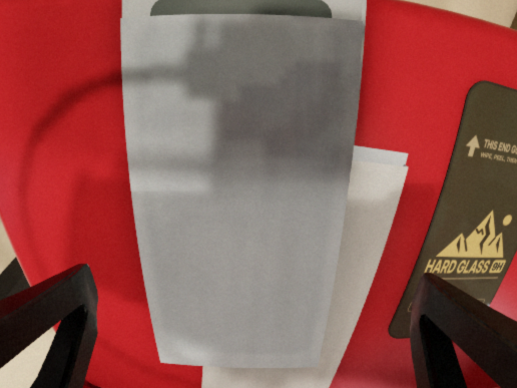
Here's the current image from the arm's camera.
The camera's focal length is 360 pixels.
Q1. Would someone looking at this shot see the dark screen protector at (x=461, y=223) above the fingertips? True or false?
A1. True.

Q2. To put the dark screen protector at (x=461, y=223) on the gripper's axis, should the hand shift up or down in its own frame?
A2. To aim directly at the dark screen protector at (x=461, y=223), the end effector must shift, in its own frame, down.

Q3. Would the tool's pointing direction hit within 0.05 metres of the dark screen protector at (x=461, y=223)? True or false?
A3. false

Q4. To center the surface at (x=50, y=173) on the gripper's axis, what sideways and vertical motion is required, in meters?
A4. Roughly 0.094 metres to the left and 0.007 metres up.

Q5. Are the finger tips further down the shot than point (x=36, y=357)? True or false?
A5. False.

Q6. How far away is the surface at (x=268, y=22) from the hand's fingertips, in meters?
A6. Around 0.086 metres to the surface at (x=268, y=22).

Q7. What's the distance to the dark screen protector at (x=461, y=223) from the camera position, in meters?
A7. It's about 0.157 metres away.

